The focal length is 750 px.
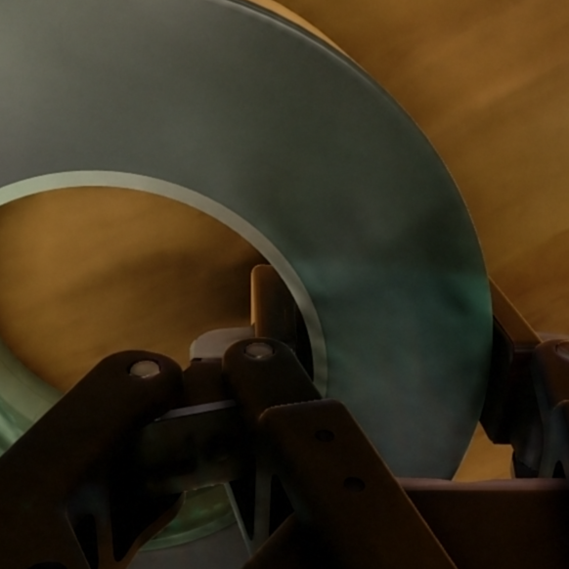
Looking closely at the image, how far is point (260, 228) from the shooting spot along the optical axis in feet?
0.408

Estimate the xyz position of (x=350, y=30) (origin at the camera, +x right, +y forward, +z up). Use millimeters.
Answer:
(14, 158, 54)

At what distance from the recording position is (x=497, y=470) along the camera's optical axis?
0.209 meters

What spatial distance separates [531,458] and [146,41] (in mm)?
94

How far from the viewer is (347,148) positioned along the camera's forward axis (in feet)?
0.393

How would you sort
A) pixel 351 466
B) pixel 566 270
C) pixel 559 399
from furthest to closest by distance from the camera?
pixel 566 270
pixel 559 399
pixel 351 466

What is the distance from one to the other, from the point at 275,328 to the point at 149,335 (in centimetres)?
5.8

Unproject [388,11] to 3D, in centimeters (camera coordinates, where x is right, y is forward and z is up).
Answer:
(2.2, 15.7, 5.7)

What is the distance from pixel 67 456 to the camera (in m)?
0.095

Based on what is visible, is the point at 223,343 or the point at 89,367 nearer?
the point at 223,343

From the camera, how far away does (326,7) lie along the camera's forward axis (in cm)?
15.5

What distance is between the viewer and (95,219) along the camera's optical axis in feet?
0.560

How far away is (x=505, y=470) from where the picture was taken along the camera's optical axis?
0.209 m

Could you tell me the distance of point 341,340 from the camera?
134mm

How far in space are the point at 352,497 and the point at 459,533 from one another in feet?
0.049

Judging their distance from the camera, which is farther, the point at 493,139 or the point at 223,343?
the point at 493,139

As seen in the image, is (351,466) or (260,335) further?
(260,335)

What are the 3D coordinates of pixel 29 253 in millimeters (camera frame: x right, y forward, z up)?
(-60, 173, 7)

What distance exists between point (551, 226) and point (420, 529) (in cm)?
11.7

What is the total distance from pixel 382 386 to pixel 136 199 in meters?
0.071

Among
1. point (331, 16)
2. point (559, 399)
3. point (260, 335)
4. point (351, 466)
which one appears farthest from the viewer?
point (331, 16)

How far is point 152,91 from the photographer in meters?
0.114

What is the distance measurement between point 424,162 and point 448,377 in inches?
1.63
